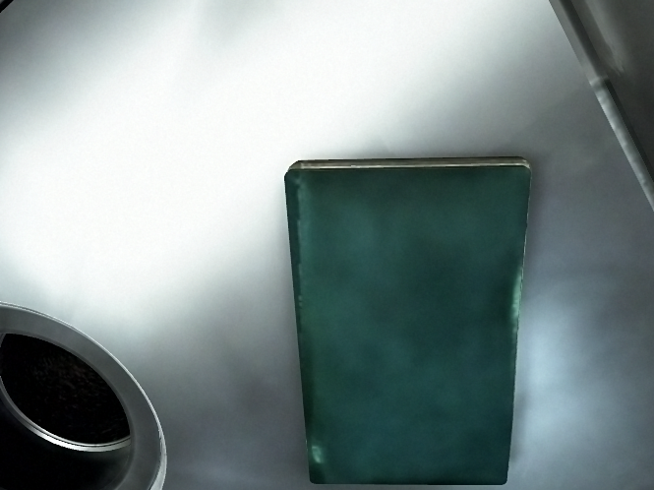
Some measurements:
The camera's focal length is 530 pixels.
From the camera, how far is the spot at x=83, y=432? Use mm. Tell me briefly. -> Depth: 281 mm.
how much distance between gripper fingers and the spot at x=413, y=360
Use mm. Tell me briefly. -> 64 mm in a straight line.
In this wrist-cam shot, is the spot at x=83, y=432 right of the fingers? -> no
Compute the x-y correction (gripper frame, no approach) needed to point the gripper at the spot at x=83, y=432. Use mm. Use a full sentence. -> Move the gripper 160 mm to the left and 103 mm down.
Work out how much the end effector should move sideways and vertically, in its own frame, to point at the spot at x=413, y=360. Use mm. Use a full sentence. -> Move the gripper 7 mm to the right and 10 mm down.
